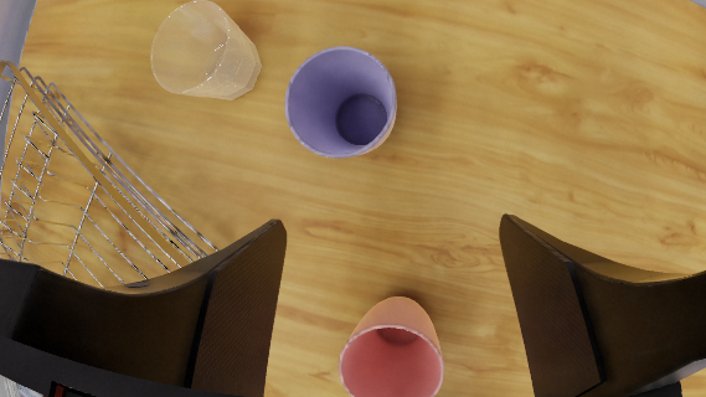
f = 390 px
(1) Estimate the camera's range to the pink cup at [403, 360]. Measure in cm.
Solution: 34
(2) Is the purple cup at [335, 103]'s width bigger than 3.3 centimetres?
Solution: Yep
(3) How far is the purple cup at [335, 103] from the silver wire dish rack at [176, 256] in cm?
Solution: 19
(4) Camera distance of the silver wire dish rack at [176, 256] in cm?
Solution: 27
